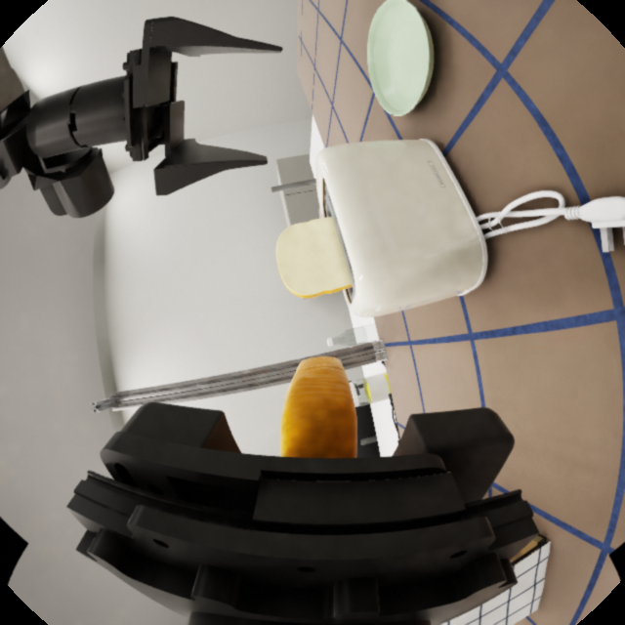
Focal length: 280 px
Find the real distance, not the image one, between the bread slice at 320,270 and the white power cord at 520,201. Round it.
Around 10 inches.
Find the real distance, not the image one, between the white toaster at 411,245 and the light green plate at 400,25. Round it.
Around 14 inches.
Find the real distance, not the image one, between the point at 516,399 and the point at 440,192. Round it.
Around 10 inches.
